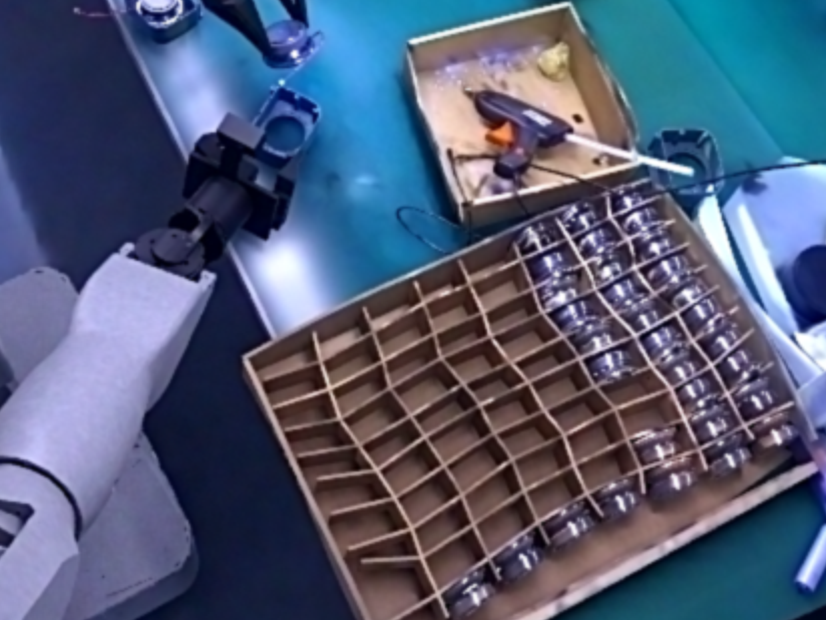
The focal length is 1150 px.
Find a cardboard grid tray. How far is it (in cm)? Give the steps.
Pixel: (494, 422)
Edge pixels: (313, 521), (757, 317)
Apparent size = √((757 - 313)² + (521 - 317)²) = 489 px
Physical size ≈ 49.2 cm
Depth = focal length × physical size / apparent size = 1150 × 49.2 / 489 = 115.7 cm
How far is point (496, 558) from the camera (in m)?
1.03
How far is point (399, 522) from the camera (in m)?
1.07
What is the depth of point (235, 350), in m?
1.94
